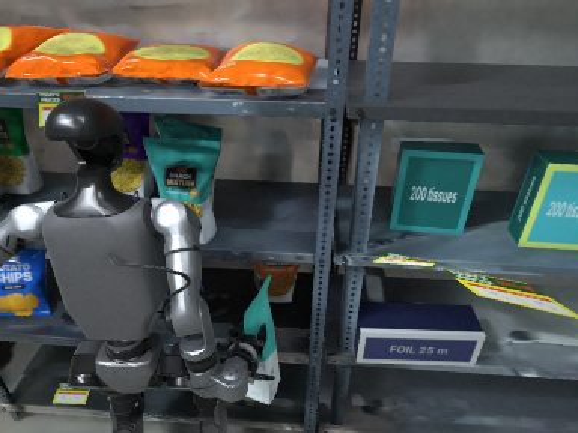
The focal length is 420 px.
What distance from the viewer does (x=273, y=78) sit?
0.831m

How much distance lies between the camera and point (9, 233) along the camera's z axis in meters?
0.800

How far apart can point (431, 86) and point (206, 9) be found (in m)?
0.635

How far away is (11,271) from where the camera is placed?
4.304 ft

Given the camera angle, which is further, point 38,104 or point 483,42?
point 483,42

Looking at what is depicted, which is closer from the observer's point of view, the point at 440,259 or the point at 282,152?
the point at 440,259

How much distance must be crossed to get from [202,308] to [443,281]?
1062 millimetres

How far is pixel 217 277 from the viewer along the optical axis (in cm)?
153.6

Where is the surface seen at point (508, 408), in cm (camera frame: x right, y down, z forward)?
(79.6, 69.7, 152.9)

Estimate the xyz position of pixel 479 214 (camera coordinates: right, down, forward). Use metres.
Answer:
(0.551, -0.007, 1.217)

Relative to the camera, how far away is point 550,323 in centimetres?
136.8

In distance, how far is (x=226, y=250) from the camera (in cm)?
105.8

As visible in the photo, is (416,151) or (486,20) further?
(486,20)

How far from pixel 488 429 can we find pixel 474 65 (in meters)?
1.208

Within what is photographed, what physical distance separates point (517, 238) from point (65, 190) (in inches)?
51.70

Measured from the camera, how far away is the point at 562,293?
1489mm

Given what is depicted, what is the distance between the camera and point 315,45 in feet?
3.840
